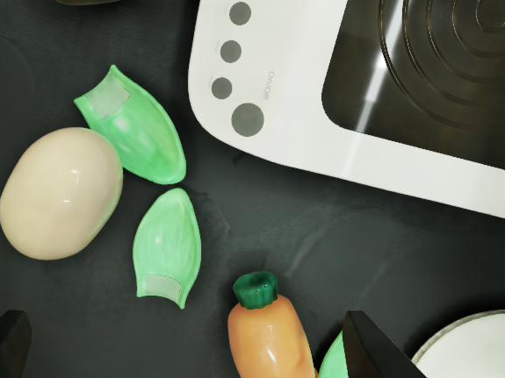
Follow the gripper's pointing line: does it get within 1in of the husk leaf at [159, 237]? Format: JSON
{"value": false}
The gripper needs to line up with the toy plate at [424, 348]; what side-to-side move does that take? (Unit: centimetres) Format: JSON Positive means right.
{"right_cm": 11.3}
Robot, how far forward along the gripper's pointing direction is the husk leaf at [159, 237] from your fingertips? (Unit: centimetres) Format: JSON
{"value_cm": 9.4}
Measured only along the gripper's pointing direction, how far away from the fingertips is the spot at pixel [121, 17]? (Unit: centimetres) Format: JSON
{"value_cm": 13.0}
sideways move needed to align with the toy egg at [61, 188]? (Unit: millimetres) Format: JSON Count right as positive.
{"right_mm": -52}
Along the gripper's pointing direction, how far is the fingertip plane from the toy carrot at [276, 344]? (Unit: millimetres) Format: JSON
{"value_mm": 50}
